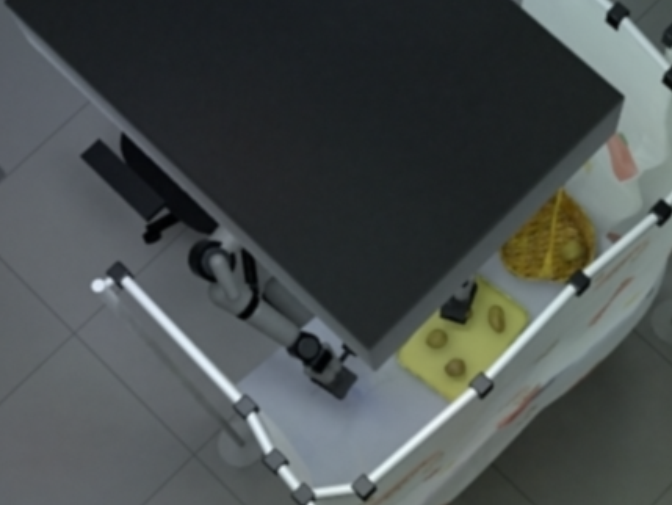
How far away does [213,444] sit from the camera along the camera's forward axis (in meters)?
4.121

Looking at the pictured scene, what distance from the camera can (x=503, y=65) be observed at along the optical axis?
4.683ft

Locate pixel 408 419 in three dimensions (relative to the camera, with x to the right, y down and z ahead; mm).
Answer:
(177, 410, 3341)

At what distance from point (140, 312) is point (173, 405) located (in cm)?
31.4

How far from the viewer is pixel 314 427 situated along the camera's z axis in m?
3.357

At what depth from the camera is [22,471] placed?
4150mm

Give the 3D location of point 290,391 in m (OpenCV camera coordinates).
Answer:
(-0.113, 0.344, 3.391)

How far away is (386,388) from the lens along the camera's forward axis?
3.371 metres

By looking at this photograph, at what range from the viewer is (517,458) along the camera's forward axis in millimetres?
4022

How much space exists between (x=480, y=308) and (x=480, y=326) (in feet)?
0.160

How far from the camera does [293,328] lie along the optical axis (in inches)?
117.28

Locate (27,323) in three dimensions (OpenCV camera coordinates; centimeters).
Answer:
(-95.2, 22.2, 429.4)

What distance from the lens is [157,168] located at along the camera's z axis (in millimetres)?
3892

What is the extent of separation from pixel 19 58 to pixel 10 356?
100.1cm

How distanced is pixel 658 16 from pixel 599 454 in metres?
1.453

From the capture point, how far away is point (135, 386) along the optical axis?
13.779 feet
